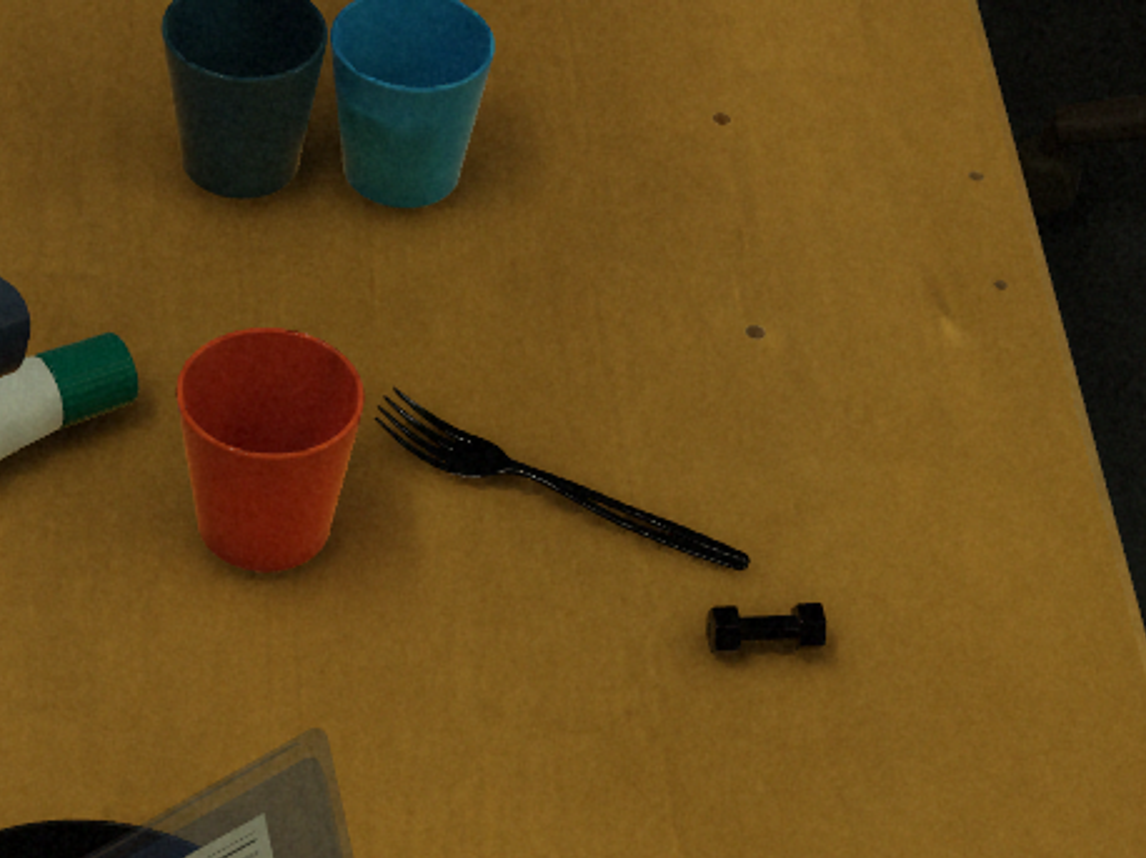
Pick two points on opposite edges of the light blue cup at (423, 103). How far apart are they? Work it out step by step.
Actual size ≈ 6.7 cm
Endpoints: (338, 103), (479, 103)
Size in the image = 479 - 338 = 141 px
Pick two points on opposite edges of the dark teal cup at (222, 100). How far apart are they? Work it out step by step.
Actual size ≈ 6.6 cm
Endpoints: (173, 100), (312, 100)
Size in the image = 312 - 173 = 139 px
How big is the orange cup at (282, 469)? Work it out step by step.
Actual size ≈ 10.3 cm
Endpoints: (259, 327), (298, 564)
Size in the image = √((298 - 259)² + (564 - 327)²) = 240 px
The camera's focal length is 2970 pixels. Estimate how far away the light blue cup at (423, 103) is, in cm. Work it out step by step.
Distance = focal length · actual size / size in the image = 2970 · 6.7 / 141 = 141.1 cm
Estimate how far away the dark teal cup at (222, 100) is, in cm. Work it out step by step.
Distance = focal length · actual size / size in the image = 2970 · 6.6 / 139 = 141.0 cm
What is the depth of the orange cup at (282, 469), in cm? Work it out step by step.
Distance = focal length · actual size / size in the image = 2970 · 10.3 / 240 = 127.5 cm
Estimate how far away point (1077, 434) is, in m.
1.395
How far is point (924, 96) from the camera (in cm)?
155.6
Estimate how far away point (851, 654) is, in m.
1.286
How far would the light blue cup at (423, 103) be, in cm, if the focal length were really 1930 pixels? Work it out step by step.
Distance = focal length · actual size / size in the image = 1930 · 6.7 / 141 = 91.7 cm
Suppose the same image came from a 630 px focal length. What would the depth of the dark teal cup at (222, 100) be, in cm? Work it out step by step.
Distance = focal length · actual size / size in the image = 630 · 6.6 / 139 = 29.9 cm
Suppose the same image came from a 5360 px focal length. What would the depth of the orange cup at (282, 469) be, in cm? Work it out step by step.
Distance = focal length · actual size / size in the image = 5360 · 10.3 / 240 = 230.0 cm
